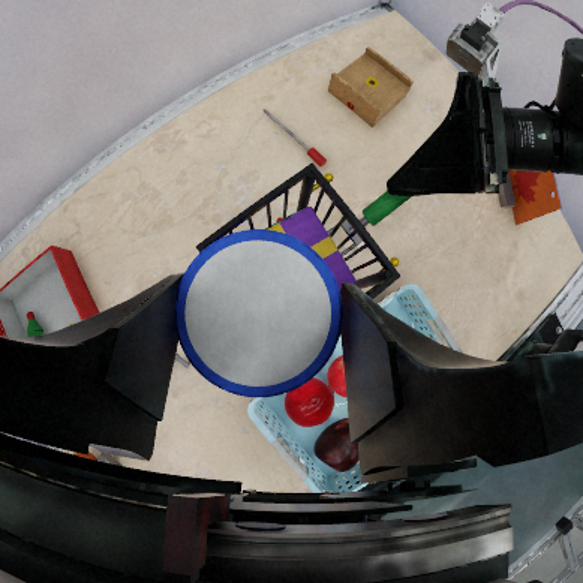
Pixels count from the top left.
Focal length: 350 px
Can you tell how far pixel (x=128, y=80) is from the camera?
A: 77.3 centimeters
B: 25.2 centimeters
C: 135.4 centimeters
D: 44.1 centimeters
Answer:
D
What's the spatial distance between pixel (x=128, y=80) and the drum located at (x=255, y=330)?
A: 113.9 centimeters
B: 53.0 centimeters
Answer:
B
From where the camera sits, does the black barred tower located at (x=313, y=176) lie nearer than the red fake fruit located at (x=307, y=411)?
A: No
B: Yes
Answer:
B
What's the as-the-crow-flies distance from the red fake fruit located at (x=307, y=411) to the black barred tower located at (x=313, y=176)?
A: 34.2 centimeters
B: 125.9 centimeters
C: 17.8 centimeters
D: 65.6 centimeters
Answer:
A
Along the viewing direction, how far away is the drum located at (x=255, y=330)?
A: 26.4 centimeters
B: 51.8 centimeters
C: 13.4 centimeters
Answer:
C
